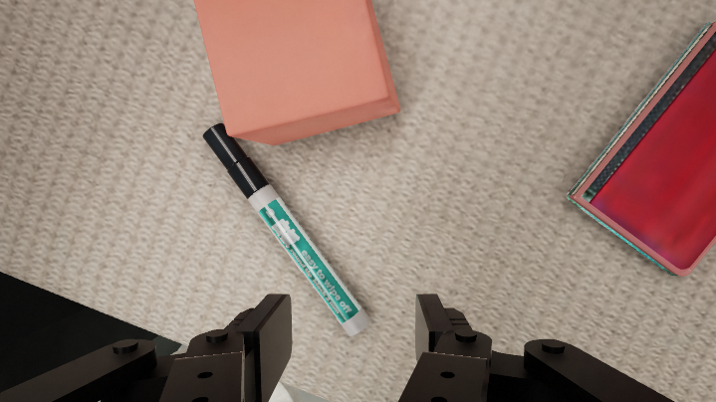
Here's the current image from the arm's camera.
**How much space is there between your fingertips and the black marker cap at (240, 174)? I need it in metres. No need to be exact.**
0.15 metres.

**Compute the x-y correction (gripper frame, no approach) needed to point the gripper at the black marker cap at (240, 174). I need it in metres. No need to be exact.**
Move the gripper 0.07 metres to the left and 0.05 metres up.

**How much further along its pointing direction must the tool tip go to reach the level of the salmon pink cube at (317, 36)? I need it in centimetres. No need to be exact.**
About 7 centimetres along the axis.

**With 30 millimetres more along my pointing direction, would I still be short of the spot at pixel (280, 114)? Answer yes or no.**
Yes.

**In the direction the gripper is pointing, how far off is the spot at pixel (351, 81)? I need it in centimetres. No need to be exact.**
The spot at pixel (351, 81) is 7 centimetres ahead.

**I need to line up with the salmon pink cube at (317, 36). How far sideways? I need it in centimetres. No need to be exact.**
2 centimetres to the left, approximately.

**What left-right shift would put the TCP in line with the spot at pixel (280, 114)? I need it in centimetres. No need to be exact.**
Looks like 4 centimetres to the left.

